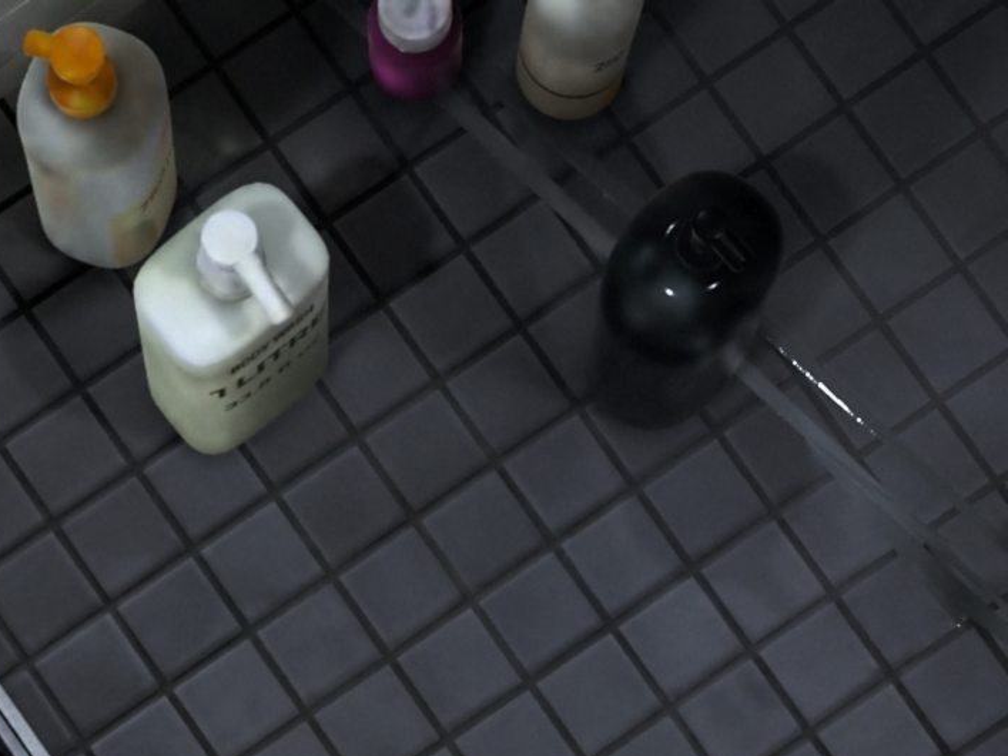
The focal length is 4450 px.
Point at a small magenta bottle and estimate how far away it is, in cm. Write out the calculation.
Location: (405, 36)
Endpoints: (369, 50), (461, 50)
Size in pixels = 461 - 369 = 92 px
Actual size ≈ 4.7 cm
Depth = focal length · actual size / size in pixels = 4450 · 4.7 / 92 = 227.3 cm
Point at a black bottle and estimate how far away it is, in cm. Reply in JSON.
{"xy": [696, 281], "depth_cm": 207.3}
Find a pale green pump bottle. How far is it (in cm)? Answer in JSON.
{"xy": [211, 377], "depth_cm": 206.9}
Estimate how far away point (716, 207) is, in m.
2.015
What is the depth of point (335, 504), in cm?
226.5
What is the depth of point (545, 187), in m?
2.288
